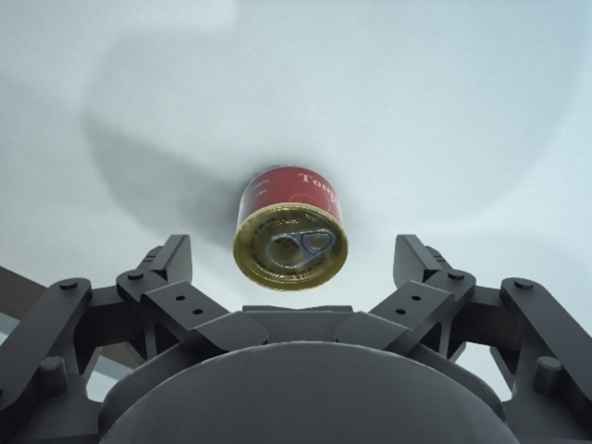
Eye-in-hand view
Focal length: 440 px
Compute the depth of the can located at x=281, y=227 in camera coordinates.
About 19.5 cm.

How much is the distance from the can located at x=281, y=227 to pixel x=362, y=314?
About 9.7 cm.

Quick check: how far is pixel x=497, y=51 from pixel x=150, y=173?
About 16.6 cm.

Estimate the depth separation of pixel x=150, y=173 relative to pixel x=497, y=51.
About 3.2 cm.

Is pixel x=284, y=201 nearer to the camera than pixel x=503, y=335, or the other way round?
Pixel x=503, y=335.

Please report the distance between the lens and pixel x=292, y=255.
About 20.7 cm.

